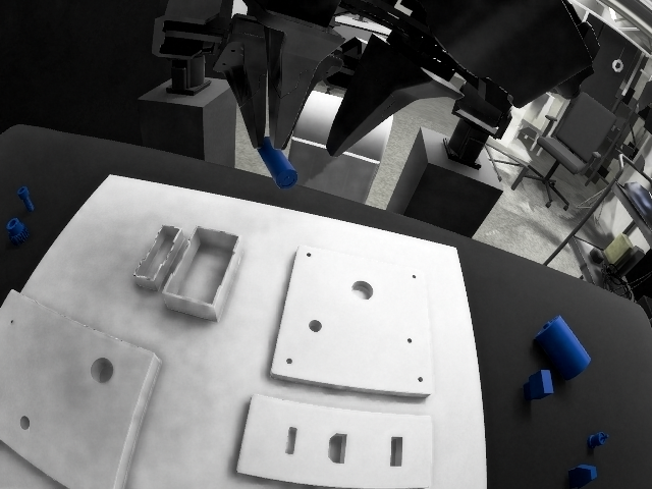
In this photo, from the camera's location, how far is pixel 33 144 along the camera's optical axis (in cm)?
29.4

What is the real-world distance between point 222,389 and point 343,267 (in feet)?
0.427

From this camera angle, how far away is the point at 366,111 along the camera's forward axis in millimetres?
144

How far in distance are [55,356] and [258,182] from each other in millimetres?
250

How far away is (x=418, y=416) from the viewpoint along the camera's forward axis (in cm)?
17.1

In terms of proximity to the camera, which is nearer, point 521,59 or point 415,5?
point 521,59

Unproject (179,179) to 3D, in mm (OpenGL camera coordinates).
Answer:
(-156, 69, -296)

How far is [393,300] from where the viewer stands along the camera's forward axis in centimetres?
23.0

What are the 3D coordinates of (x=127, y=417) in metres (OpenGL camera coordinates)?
(-0.113, -0.098, -0.129)

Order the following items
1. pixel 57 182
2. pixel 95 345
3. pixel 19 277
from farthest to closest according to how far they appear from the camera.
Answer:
pixel 57 182
pixel 19 277
pixel 95 345

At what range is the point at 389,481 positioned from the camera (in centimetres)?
13.9

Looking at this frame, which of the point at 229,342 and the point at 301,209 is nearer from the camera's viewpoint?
the point at 229,342

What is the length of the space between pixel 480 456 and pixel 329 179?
0.505 metres

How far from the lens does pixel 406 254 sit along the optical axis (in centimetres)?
27.8

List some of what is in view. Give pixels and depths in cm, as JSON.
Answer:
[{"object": "thick blue cylinder", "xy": [571, 351], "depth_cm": 20.6}]

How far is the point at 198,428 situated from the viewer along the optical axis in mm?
148

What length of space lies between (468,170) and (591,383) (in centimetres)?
35.9

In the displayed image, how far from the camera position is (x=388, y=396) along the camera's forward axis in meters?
0.185
